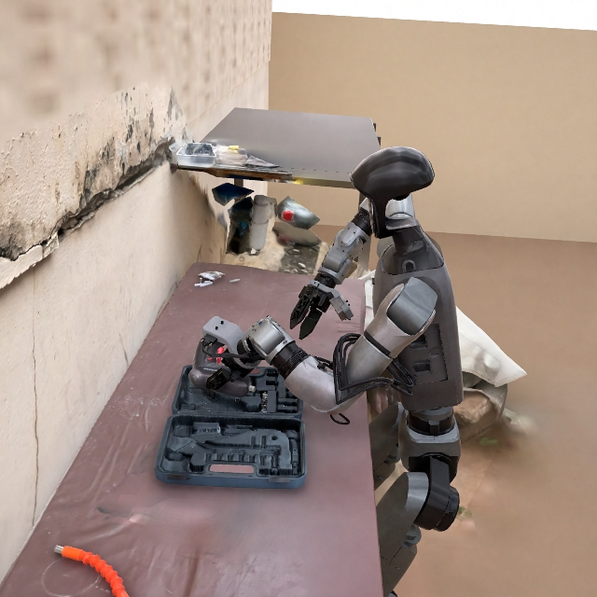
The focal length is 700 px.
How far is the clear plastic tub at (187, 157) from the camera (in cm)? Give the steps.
Real span ≈ 11.4 cm
Opposite edges: (176, 155), (216, 155)
Span in pixels = 216 - 176 = 40 px
Depth = focal length · real span / span in pixels = 700 · 11.4 / 40 = 199.5 cm
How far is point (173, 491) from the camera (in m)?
1.135
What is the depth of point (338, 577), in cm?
98.1
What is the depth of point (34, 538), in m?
1.020
